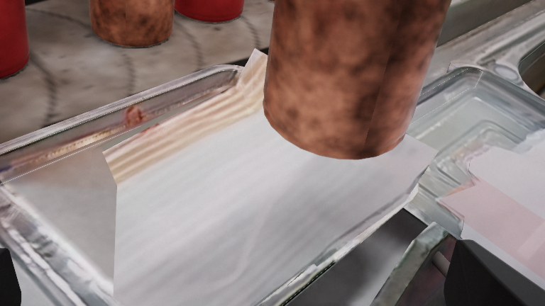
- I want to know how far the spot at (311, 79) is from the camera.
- roughly 271 mm
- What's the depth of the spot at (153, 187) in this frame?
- roughly 406 mm
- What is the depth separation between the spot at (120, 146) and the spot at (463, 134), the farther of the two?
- roughly 168 mm
